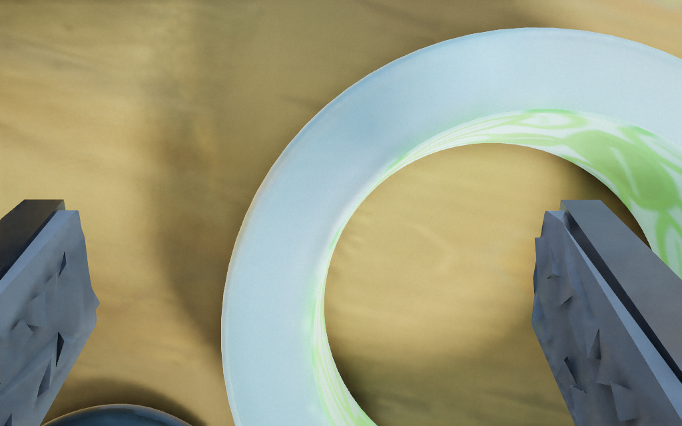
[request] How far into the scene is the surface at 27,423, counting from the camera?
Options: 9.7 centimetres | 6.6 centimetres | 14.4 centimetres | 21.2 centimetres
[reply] 6.6 centimetres
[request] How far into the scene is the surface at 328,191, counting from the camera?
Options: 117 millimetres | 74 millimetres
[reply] 117 millimetres
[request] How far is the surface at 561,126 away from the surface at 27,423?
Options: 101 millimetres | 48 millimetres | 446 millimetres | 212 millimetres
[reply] 101 millimetres
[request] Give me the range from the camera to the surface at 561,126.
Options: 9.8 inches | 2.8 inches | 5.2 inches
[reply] 5.2 inches
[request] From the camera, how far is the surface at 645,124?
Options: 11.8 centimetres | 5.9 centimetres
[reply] 11.8 centimetres
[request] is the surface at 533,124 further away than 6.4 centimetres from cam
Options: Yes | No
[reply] Yes
